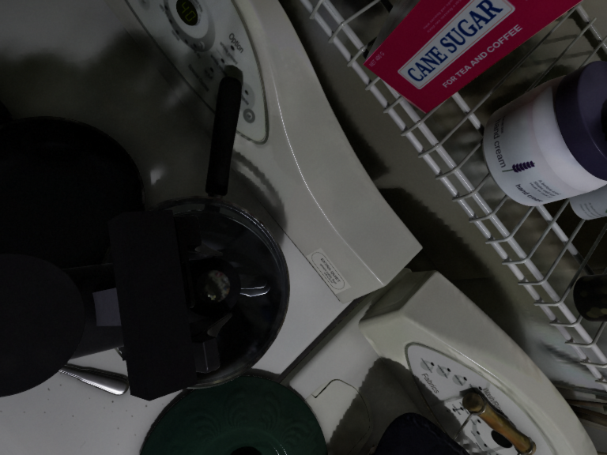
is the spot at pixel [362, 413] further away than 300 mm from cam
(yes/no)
yes

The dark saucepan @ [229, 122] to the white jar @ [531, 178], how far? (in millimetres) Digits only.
311

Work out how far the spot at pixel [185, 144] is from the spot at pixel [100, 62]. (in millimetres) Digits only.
153

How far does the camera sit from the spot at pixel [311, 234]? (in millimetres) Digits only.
594

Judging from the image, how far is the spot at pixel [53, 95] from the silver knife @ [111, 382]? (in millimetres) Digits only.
367

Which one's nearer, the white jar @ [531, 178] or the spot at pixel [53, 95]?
white jar @ [531, 178]

